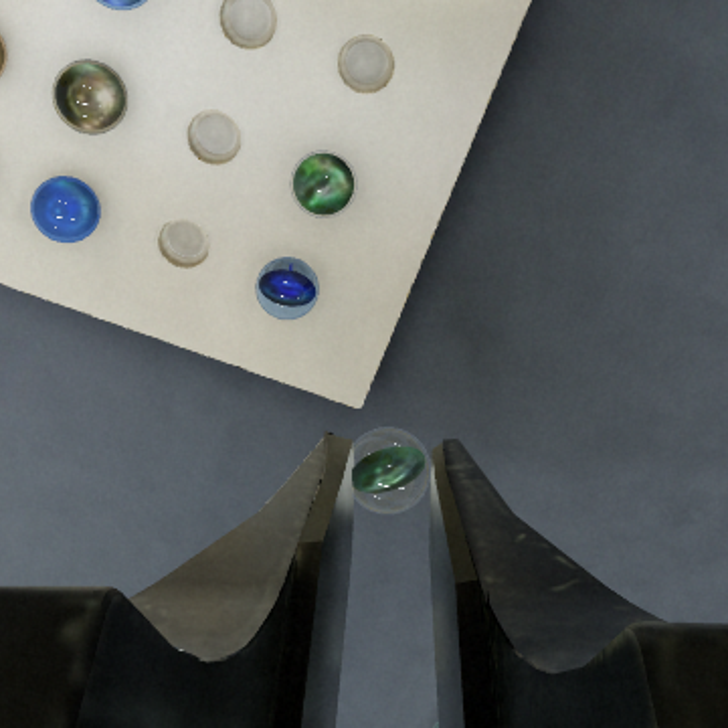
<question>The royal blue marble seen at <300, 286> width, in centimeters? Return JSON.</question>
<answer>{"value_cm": 1.3}</answer>
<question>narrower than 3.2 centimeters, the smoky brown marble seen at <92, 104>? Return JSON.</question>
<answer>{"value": true}</answer>
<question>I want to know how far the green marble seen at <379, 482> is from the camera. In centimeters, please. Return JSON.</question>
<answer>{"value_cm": 14.2}</answer>
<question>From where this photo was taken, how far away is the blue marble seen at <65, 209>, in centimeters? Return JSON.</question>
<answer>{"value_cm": 17.9}</answer>
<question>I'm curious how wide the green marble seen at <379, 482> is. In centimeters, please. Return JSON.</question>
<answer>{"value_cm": 1.3}</answer>
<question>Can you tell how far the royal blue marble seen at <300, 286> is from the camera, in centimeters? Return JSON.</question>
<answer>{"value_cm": 18.5}</answer>
